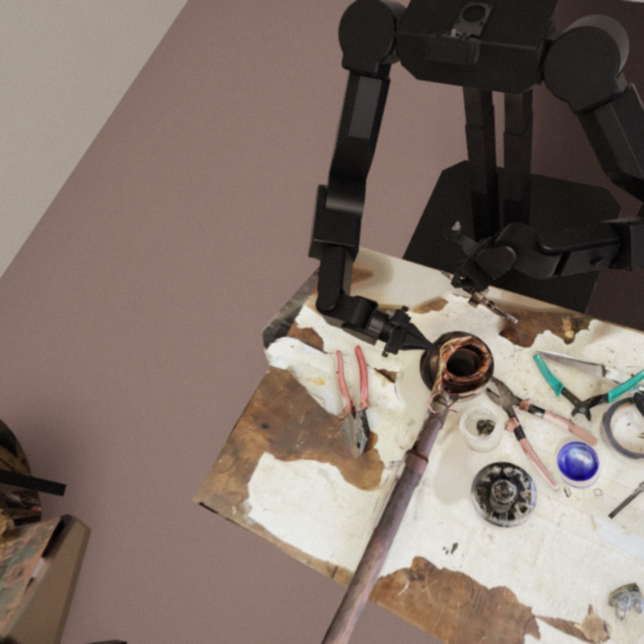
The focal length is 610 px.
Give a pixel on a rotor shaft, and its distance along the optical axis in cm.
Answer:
(475,303), 123.3 cm

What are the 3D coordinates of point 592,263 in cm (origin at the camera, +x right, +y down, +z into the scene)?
(48.6, -10.5, 109.3)

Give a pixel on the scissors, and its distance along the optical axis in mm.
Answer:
(582,363), 1234 mm

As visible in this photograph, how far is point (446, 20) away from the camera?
3.578 ft

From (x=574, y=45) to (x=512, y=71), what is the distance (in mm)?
112

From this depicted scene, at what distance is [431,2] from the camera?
1118 millimetres

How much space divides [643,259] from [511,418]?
0.387m

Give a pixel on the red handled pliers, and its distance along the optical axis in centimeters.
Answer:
(359, 428), 131.1 centimeters

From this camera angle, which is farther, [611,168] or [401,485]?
[401,485]

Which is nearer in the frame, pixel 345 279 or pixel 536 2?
pixel 536 2

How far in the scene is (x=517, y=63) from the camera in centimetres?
105.4

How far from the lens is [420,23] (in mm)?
1105

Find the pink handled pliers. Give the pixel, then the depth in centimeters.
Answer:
[506, 403], 124.5 centimeters

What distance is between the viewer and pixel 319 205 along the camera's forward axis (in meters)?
1.334

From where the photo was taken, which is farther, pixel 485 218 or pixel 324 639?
pixel 485 218

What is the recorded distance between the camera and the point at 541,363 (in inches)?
49.54

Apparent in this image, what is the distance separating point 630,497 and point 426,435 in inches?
15.15

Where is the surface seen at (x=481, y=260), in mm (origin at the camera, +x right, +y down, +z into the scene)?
(298, -115, 1133)

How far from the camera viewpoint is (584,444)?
3.856 ft

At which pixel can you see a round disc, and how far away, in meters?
[495, 495], 1.164 meters

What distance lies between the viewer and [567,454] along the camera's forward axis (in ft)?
3.884

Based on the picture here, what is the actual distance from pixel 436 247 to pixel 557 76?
1.042m

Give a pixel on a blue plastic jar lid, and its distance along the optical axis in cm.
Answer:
(580, 461), 117.2 cm
